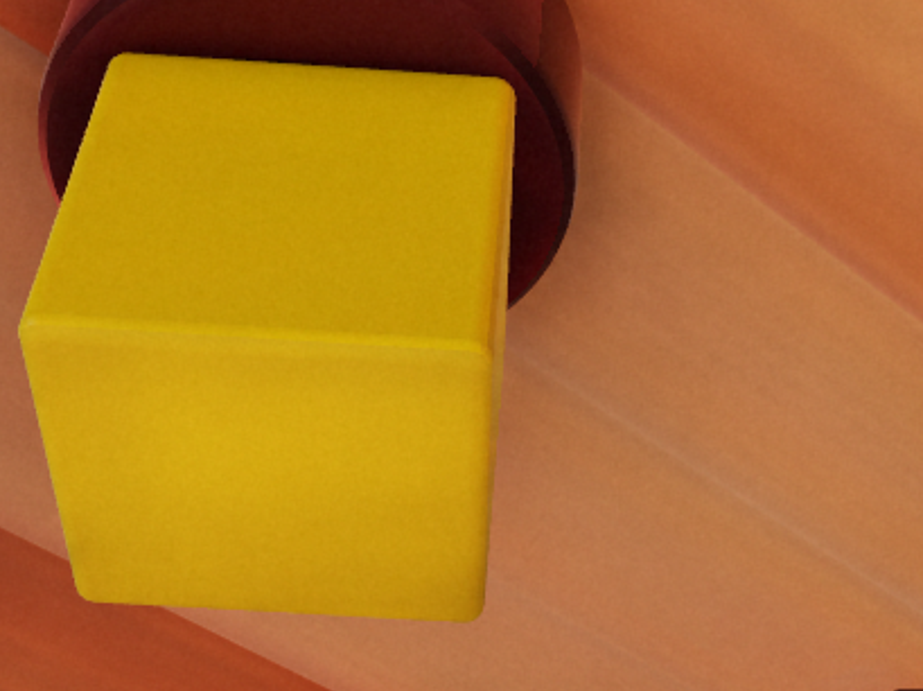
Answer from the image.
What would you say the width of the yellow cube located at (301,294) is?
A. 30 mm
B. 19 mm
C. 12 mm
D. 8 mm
A
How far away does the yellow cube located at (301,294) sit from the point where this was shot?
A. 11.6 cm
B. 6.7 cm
A
